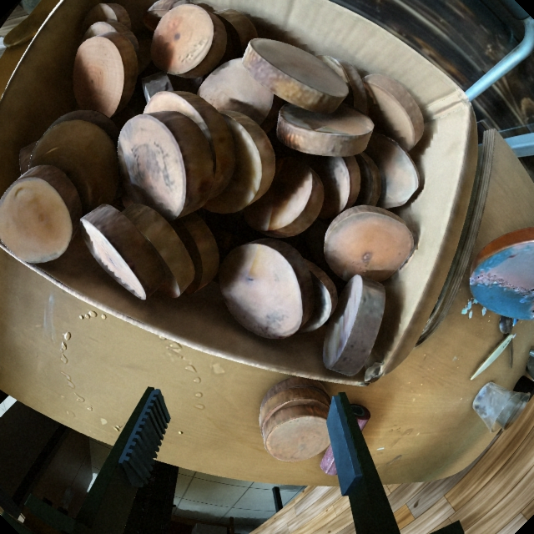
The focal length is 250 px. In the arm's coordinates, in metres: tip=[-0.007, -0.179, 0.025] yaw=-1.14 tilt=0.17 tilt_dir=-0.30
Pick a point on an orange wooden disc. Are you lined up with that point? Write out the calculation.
Orange wooden disc: pixel (381, 252)
Spot straight below the gripper: (239, 323)
Offset right in the image ≈ 0.104 m
Offset up in the image ≈ 0.071 m
Image right, in the arm's axes = (cos(yaw), sin(yaw)) = (cos(-1.14), sin(-1.14)) = (0.418, -0.909)
Image up, in the arm's axes = (-sin(yaw), cos(yaw)) = (0.909, 0.418)
Move = offset right × image right + offset up × image up = 0.104 × (0.418, -0.909) + 0.071 × (0.909, 0.418) = (0.108, -0.065) m
Target = tip + move = (-0.007, -0.179) + (0.108, -0.065) = (0.101, -0.244) m
Distance to move = √(0.108² + (-0.065)²) = 0.126 m
Lined up (within 0.02 m)? 0.126 ≥ 0.02, so no
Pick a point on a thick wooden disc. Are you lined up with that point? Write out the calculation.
Thick wooden disc: pixel (360, 306)
Spot straight below the gripper: (239, 323)
Offset right in the image ≈ 0.075 m
Offset up in the image ≈ 0.040 m
Image right, in the arm's axes = (cos(yaw), sin(yaw)) = (cos(-1.14), sin(-1.14)) = (0.418, -0.909)
Image up, in the arm's axes = (-sin(yaw), cos(yaw)) = (0.909, 0.418)
Move = offset right × image right + offset up × image up = 0.075 × (0.418, -0.909) + 0.040 × (0.909, 0.418) = (0.068, -0.051) m
Target = tip + move = (-0.007, -0.179) + (0.068, -0.051) = (0.061, -0.230) m
Distance to move = √(0.068² + (-0.051)²) = 0.085 m
Lined up (within 0.02 m)? 0.085 ≥ 0.02, so no
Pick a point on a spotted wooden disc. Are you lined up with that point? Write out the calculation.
Spotted wooden disc: pixel (182, 176)
Spot straight below the gripper: (239, 323)
Offset right in the image ≈ -0.028 m
Offset up in the image ≈ 0.115 m
Image right, in the arm's axes = (cos(yaw), sin(yaw)) = (cos(-1.14), sin(-1.14)) = (0.418, -0.909)
Image up, in the arm's axes = (-sin(yaw), cos(yaw)) = (0.909, 0.418)
Move = offset right × image right + offset up × image up = -0.028 × (0.418, -0.909) + 0.115 × (0.909, 0.418) = (0.093, 0.074) m
Target = tip + move = (-0.007, -0.179) + (0.093, 0.074) = (0.086, -0.105) m
Distance to move = √(0.093² + 0.074²) = 0.119 m
Lined up (within 0.02 m)? 0.119 ≥ 0.02, so no
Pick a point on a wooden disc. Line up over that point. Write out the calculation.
Wooden disc: pixel (38, 213)
Spot straight below the gripper: (239, 323)
Offset right in the image ≈ -0.122 m
Offset up in the image ≈ 0.103 m
Image right, in the arm's axes = (cos(yaw), sin(yaw)) = (cos(-1.14), sin(-1.14)) = (0.418, -0.909)
Image up, in the arm's axes = (-sin(yaw), cos(yaw)) = (0.909, 0.418)
Move = offset right × image right + offset up × image up = -0.122 × (0.418, -0.909) + 0.103 × (0.909, 0.418) = (0.043, 0.154) m
Target = tip + move = (-0.007, -0.179) + (0.043, 0.154) = (0.036, -0.025) m
Distance to move = √(0.043² + 0.154²) = 0.160 m
Lined up already (within 0.02 m)? 0.160 ≥ 0.02, so no
